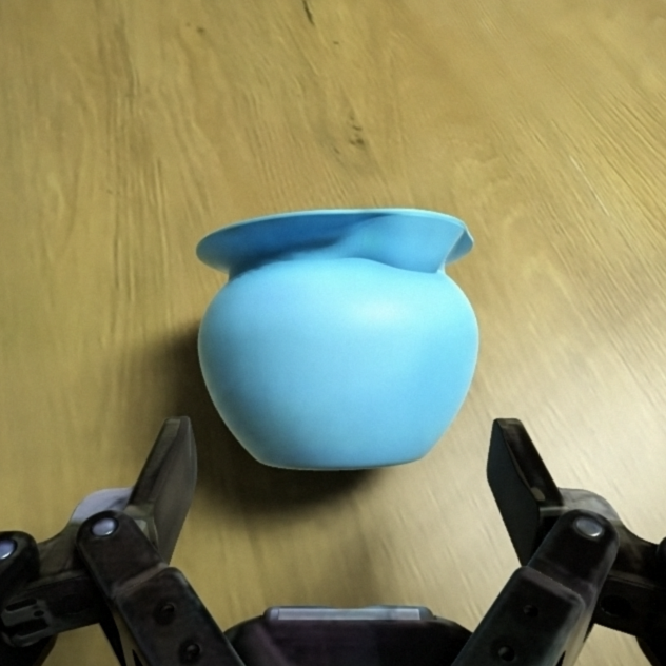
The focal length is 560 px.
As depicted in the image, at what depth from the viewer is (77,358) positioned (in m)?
0.254

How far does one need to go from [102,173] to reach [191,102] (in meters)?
0.068

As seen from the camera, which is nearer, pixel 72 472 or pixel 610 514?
pixel 610 514

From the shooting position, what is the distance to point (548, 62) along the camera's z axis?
1.133 feet

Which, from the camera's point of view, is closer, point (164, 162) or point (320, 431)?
point (320, 431)

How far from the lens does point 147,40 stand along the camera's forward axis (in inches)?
13.73

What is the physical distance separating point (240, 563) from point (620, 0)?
417mm

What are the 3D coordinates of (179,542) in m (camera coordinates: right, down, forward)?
(-0.061, 0.083, 0.221)

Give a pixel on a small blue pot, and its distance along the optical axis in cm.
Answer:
(391, 376), 15.9 cm

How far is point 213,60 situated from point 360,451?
0.917 feet

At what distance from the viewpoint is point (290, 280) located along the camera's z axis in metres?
0.164

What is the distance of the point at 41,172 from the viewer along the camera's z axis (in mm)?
302

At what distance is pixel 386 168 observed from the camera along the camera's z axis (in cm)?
30.6

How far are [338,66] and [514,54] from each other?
0.111 meters

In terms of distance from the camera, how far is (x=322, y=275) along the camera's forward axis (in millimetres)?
162

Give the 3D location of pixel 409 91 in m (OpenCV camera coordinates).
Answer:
(0.046, -0.144, 0.333)

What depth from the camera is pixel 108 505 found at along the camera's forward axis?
0.420 ft

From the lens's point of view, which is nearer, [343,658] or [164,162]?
[343,658]
